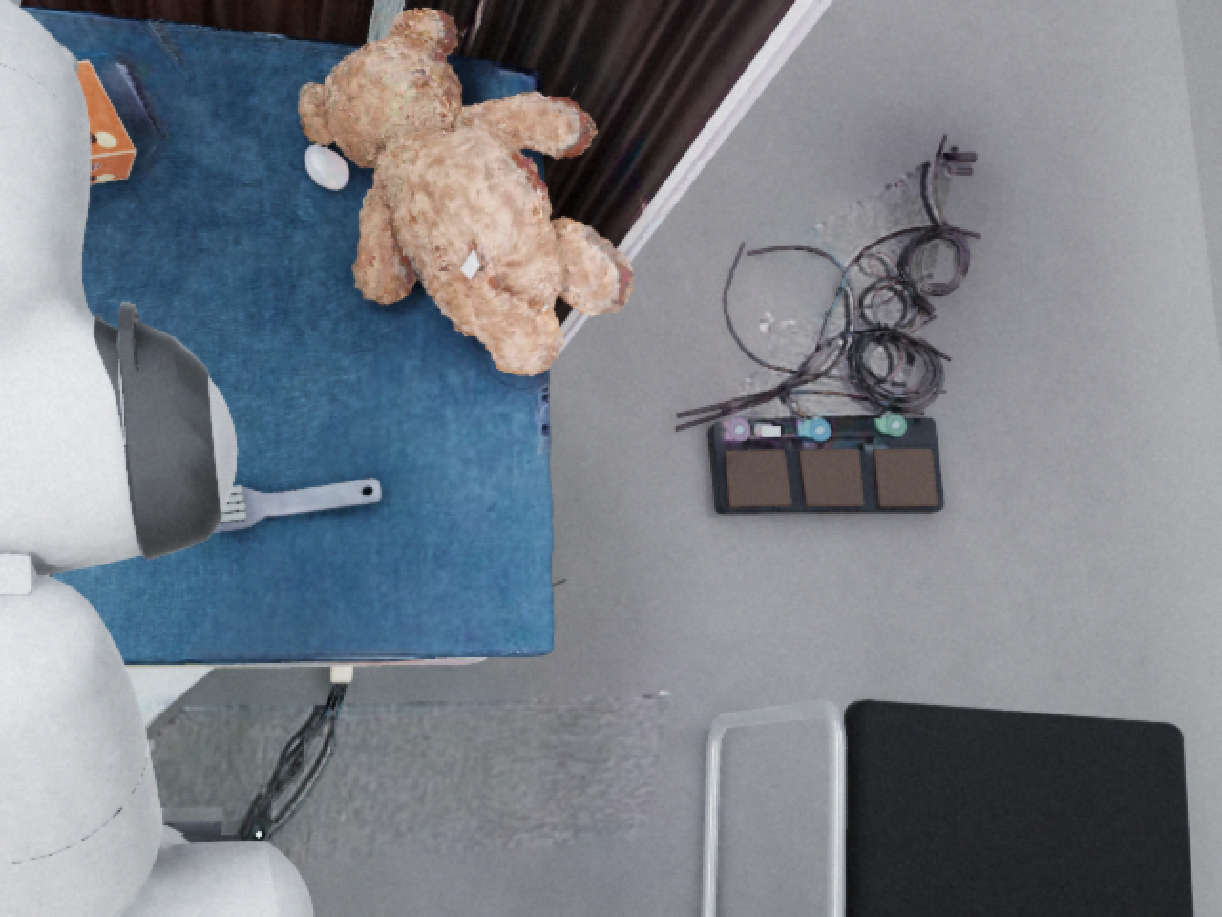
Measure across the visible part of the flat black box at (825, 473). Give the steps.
True span ≈ 15.3 cm
Endpoints: (825, 420), (826, 513)
Apparent span = sqrt((826 - 825)^2 + (513 - 420)^2) = 93 px
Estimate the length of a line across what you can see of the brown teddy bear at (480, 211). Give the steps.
True span ≈ 29.6 cm
Endpoints: (358, 49), (553, 308)
Apparent span = sqrt((553 - 358)^2 + (308 - 49)^2) = 324 px
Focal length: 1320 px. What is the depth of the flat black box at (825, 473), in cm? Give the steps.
Distance = focal length * true span / apparent span = 1320 * 15.3 / 93 = 217.2 cm
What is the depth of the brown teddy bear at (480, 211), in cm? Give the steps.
Distance = focal length * true span / apparent span = 1320 * 29.6 / 324 = 120.6 cm
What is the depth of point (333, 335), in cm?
124.0
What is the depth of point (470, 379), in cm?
126.8
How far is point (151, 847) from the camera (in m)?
0.674
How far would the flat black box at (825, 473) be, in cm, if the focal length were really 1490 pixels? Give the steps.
Distance = focal length * true span / apparent span = 1490 * 15.3 / 93 = 245.1 cm
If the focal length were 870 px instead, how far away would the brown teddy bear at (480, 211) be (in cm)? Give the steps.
Distance = focal length * true span / apparent span = 870 * 29.6 / 324 = 79.5 cm
